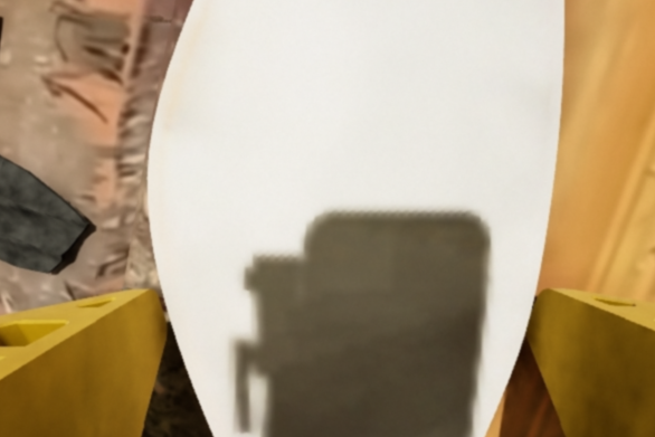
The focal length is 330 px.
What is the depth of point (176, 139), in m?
0.070
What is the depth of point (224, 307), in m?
0.078
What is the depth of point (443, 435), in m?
0.085
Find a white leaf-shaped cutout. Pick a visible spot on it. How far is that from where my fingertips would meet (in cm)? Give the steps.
Where the fingertips would meet: pixel (350, 305), depth ~ 8.0 cm
White leaf-shaped cutout: pixel (330, 151), depth ~ 7.1 cm
Ahead = object depth - fingertip depth = 7.1 - 8.0 = -0.9 cm
Right of the fingertips ~ -0.5 cm
Down from the fingertips ~ -3.4 cm
Distance = sqrt(ahead**2 + right**2 + down**2) = sqrt((-0.9)**2 + (-0.5)**2 + (-3.4)**2) = 3.6 cm
